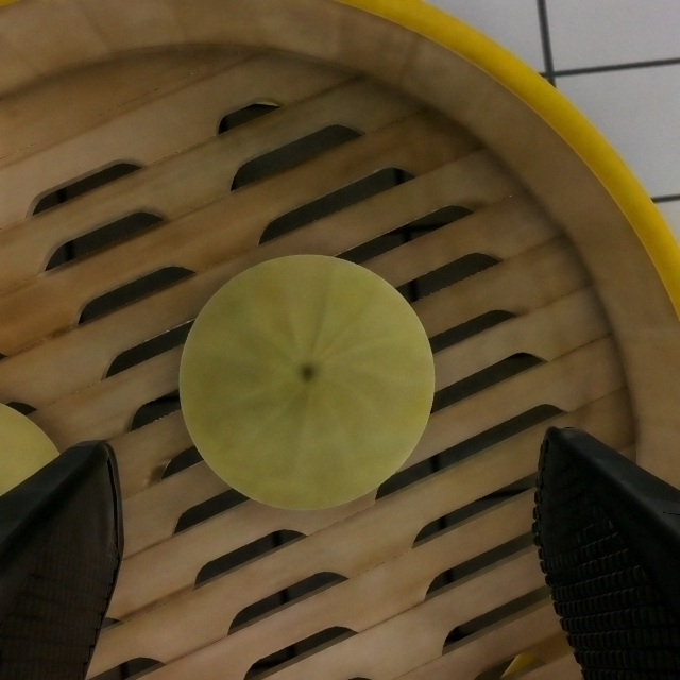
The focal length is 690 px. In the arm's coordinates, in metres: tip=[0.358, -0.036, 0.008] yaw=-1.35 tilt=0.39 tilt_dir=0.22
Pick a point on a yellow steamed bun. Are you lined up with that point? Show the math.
Yellow steamed bun: at (307, 406)
Going straight down, the gripper lands at: (326, 463)
Gap right in the picture: about -0.003 m
Gap up in the picture: about 0.012 m
Picture right, in the arm's axes = (cos(yaw), sin(yaw)) = (cos(-1.35), sin(-1.35)) = (0.219, -0.976)
Picture up, in the arm's axes = (-sin(yaw), cos(yaw)) = (0.976, 0.219)
Move = gap right * picture right + gap up * picture up = -0.003 * (0.219, -0.976) + 0.012 * (0.976, 0.219) = (0.011, 0.006) m
Goal = tip + move = (0.358, -0.036) + (0.011, 0.006) = (0.369, -0.030) m
Distance to move = sqrt(0.011^2 + 0.006^2) = 0.013 m
Lined up (within 0.02 m)? 0.013 < 0.02, so yes
